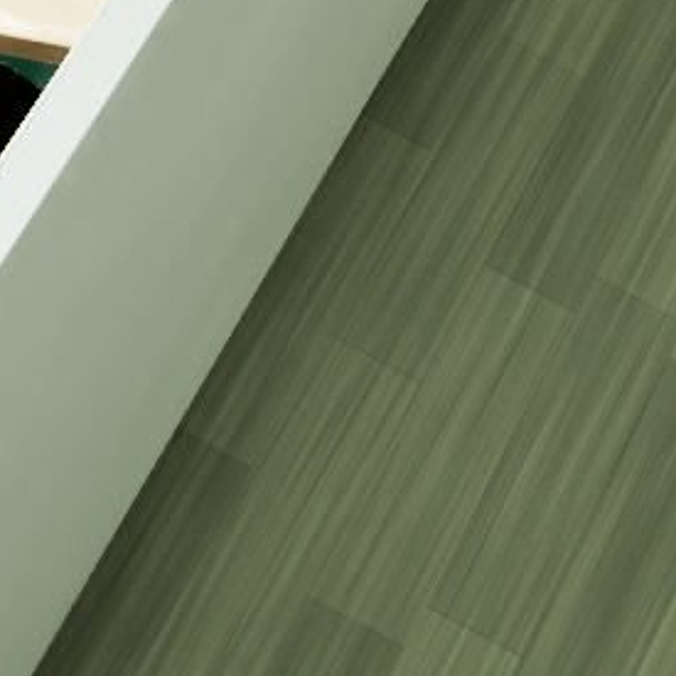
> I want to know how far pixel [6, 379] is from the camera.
1.15 meters.
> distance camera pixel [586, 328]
2.77 meters.
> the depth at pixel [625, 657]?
2.63 meters.
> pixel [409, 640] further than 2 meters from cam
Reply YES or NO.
YES.
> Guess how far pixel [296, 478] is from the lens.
2.64 meters.
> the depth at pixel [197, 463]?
2.62 meters.
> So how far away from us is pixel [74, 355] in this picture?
1.32 meters.
